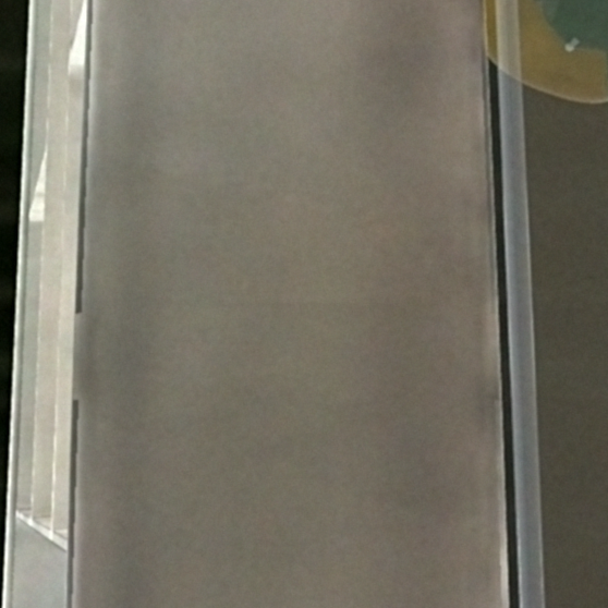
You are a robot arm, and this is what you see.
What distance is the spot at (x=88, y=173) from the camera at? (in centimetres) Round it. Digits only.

8

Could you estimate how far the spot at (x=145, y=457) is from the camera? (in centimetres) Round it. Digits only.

8

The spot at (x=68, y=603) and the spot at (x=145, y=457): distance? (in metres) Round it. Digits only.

0.01

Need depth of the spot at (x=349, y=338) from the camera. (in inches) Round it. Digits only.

3

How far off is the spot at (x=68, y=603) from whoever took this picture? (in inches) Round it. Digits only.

3

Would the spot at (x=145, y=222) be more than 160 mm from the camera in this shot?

no

